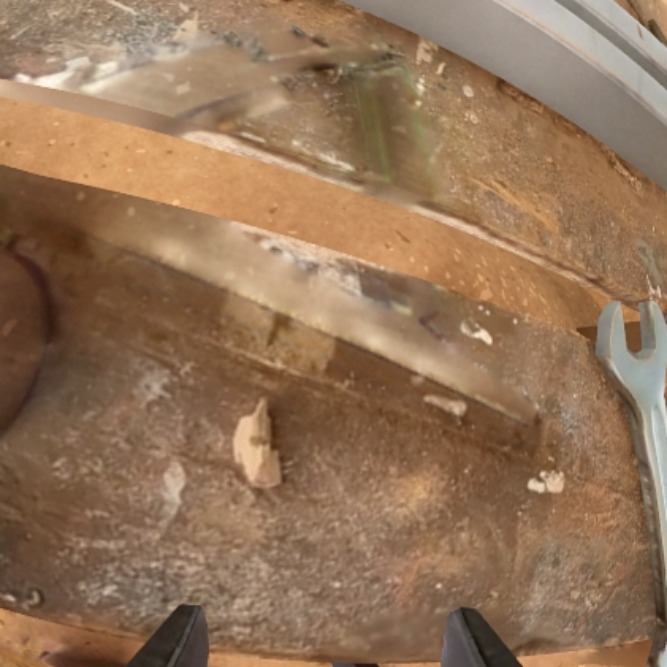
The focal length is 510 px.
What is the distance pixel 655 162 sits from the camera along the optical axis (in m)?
0.230

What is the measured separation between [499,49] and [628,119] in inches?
2.93

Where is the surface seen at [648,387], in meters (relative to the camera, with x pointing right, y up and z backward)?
(0.155, -0.023, -0.217)

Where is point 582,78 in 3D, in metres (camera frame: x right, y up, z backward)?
(0.112, 0.117, -0.192)

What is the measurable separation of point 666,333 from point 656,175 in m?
0.091

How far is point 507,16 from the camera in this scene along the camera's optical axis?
0.171m

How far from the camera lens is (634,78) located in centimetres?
19.2

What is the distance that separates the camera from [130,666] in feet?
0.209

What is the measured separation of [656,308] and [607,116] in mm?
98

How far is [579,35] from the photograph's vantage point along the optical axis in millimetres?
180

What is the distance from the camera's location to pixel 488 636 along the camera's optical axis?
7.8 centimetres

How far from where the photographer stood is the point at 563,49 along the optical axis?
17.9 centimetres

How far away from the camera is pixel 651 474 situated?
0.708 feet

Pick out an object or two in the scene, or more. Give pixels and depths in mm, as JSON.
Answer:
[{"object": "open end wrench", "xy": [636, 392], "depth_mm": 213}]
